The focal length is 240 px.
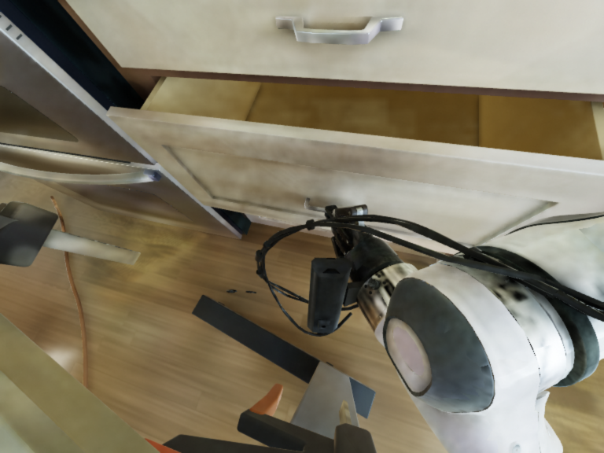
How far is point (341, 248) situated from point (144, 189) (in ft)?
2.010

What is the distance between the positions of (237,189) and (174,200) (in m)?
0.326

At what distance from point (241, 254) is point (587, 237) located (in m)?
0.986

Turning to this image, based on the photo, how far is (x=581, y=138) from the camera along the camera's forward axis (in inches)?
11.11

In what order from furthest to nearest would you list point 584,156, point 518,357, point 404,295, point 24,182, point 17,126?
1. point 24,182
2. point 17,126
3. point 584,156
4. point 404,295
5. point 518,357

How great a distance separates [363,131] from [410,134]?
0.372 ft

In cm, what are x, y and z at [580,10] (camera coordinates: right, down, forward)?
(22.5, -17.4, 19.2)

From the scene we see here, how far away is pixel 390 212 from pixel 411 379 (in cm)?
29.1

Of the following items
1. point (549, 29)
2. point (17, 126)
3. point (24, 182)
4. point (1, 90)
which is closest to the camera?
point (549, 29)

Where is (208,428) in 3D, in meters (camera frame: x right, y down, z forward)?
(-0.315, 0.682, 0.803)

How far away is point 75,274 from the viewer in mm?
1097

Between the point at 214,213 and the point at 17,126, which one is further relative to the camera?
the point at 214,213

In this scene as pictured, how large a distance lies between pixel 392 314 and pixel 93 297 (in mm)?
1330

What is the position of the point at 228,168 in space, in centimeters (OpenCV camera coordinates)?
(-13.3, -10.4, 42.9)

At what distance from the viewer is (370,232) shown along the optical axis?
0.187 m

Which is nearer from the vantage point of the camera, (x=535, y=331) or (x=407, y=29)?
(x=535, y=331)

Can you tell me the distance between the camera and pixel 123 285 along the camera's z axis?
104.5 centimetres

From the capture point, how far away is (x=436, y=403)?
0.536 ft

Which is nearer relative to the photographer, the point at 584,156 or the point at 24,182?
the point at 584,156

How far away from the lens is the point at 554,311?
0.136 metres

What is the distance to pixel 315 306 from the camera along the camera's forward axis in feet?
0.957

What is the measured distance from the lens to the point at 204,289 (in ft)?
3.240

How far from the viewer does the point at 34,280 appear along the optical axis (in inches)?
43.91
